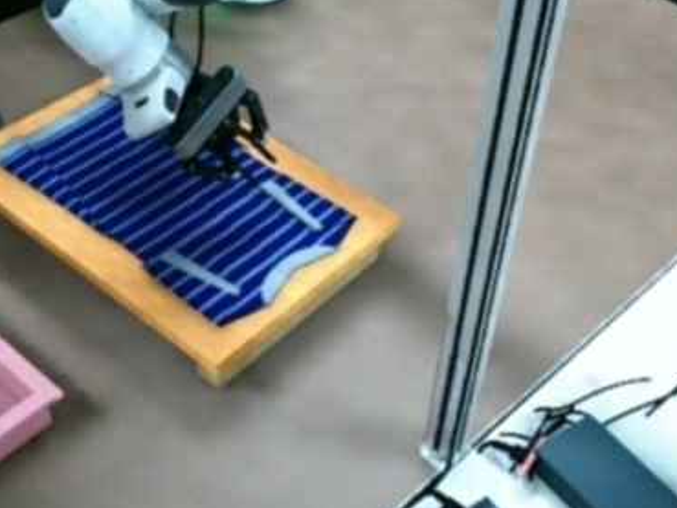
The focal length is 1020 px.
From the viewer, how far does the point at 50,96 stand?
1732 millimetres

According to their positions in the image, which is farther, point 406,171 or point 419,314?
point 406,171

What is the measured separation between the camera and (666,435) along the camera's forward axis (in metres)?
1.300

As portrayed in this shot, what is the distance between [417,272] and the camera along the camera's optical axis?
1484 millimetres

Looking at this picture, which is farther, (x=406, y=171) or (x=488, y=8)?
(x=488, y=8)

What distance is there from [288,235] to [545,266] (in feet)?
1.283

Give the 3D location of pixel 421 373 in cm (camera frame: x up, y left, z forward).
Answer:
(-15.7, -10.9, 135.3)

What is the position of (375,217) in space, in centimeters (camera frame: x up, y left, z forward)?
(5.2, -5.2, 144.0)

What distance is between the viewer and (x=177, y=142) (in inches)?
47.31

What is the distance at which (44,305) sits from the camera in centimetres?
141.0

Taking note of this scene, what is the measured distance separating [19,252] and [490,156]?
81.3cm

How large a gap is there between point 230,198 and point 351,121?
36.1 cm

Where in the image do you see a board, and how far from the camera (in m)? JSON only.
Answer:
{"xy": [90, 259], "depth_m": 1.358}

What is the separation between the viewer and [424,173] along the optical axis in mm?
1641

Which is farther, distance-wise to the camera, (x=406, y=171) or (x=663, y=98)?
(x=663, y=98)

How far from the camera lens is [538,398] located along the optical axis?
133.3 centimetres

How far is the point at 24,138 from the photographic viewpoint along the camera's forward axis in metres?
1.518

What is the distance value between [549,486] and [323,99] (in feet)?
2.671
